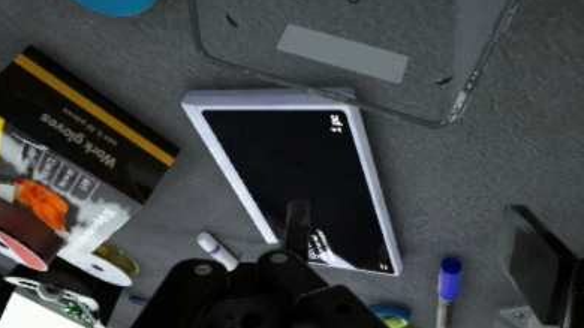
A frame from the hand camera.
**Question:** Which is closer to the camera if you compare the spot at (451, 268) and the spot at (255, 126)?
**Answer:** The spot at (255, 126), by the look of it.

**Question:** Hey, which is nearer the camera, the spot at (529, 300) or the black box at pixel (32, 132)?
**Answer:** It looks like the spot at (529, 300) is nearer.

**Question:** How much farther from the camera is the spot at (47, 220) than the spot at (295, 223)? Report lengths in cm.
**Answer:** It's 30 cm deeper.

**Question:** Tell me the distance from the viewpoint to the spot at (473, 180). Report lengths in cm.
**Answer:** It's about 30 cm away.

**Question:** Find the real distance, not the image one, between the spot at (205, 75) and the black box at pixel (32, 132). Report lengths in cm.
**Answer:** approx 13 cm

